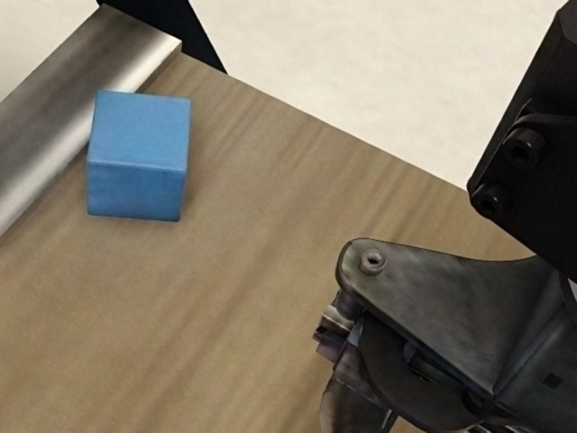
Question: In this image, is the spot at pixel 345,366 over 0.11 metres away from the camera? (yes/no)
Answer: yes

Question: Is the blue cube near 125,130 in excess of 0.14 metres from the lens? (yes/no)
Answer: yes

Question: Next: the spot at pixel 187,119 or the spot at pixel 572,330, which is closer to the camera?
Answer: the spot at pixel 572,330

